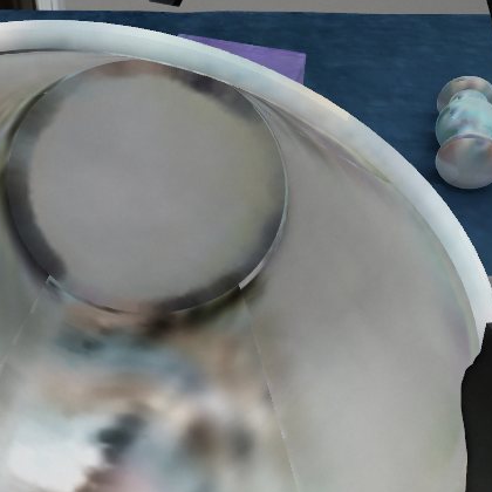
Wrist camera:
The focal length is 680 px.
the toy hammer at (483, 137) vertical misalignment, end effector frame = down: 3.7 cm
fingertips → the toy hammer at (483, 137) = 32.4 cm
